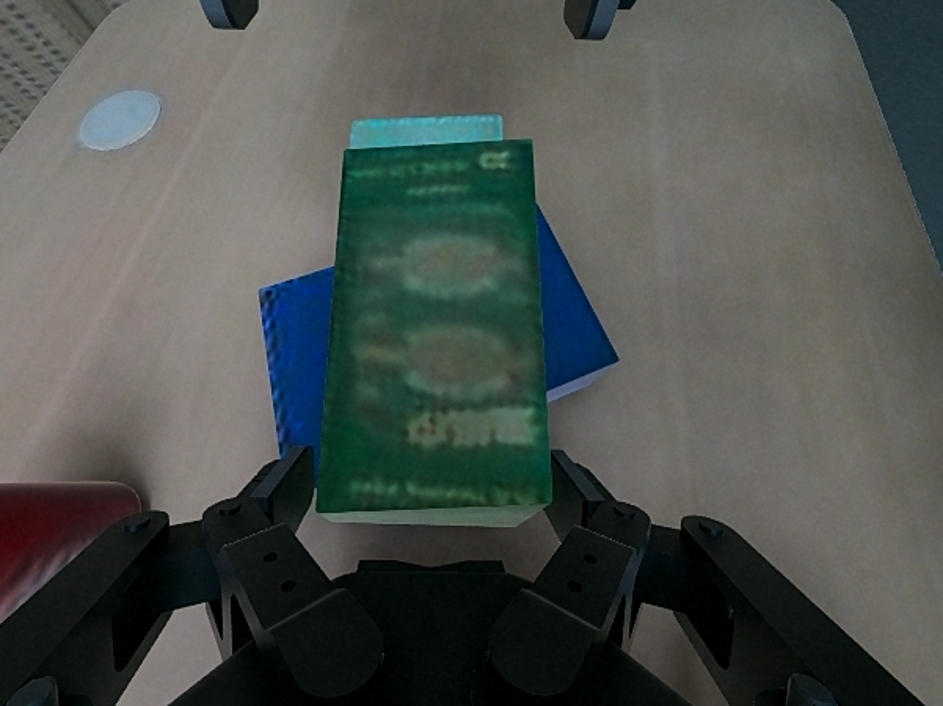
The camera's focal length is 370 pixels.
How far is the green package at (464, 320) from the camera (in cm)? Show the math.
Actual size ≈ 7.8 cm
Edges: (329, 320), (542, 320)
Size in the image = 542 − 329 = 213 px
Distance = focal length × actual size / size in the image = 370 × 7.8 / 213 = 13.5 cm
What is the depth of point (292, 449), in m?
0.132
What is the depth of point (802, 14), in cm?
30.2
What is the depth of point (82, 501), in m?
0.173
